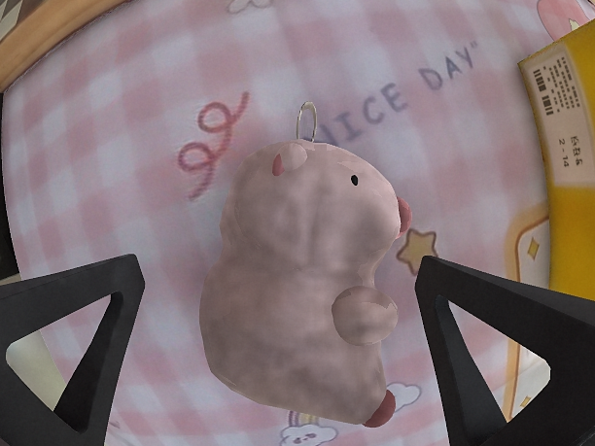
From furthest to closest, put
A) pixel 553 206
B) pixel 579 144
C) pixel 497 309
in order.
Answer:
pixel 553 206 → pixel 579 144 → pixel 497 309

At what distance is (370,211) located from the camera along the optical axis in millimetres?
74

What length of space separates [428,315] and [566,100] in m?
0.162

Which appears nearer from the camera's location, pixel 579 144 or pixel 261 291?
pixel 261 291

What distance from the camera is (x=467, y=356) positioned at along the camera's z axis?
0.064m

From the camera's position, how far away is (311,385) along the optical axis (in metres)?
0.066

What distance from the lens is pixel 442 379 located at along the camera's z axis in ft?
0.214

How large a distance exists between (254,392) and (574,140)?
0.689 feet

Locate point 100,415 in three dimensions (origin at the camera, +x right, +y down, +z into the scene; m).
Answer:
(-0.059, 0.057, 0.053)

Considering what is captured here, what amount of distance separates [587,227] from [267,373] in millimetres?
194

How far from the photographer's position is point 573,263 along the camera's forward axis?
117 mm

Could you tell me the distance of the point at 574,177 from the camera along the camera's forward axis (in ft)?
0.358

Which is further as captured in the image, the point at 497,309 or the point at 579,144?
the point at 579,144

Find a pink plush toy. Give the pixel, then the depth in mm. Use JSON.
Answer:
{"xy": [311, 262], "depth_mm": 71}

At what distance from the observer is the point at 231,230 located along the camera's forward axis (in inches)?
3.30

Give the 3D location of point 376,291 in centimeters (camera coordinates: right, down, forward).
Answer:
(2.2, 1.9, 7.3)

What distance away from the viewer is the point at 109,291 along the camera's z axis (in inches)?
2.69
